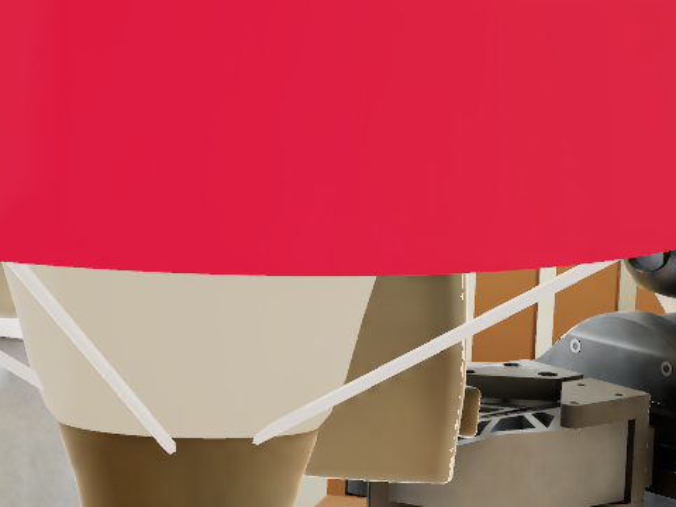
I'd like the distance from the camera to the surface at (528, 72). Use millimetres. 396
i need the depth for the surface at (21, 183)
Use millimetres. 381
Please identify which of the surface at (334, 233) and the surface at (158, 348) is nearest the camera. surface at (334, 233)
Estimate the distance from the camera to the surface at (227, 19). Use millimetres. 381
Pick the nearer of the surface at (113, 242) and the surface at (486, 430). surface at (113, 242)
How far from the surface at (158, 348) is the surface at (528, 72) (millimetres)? 81
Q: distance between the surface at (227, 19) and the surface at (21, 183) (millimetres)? 33
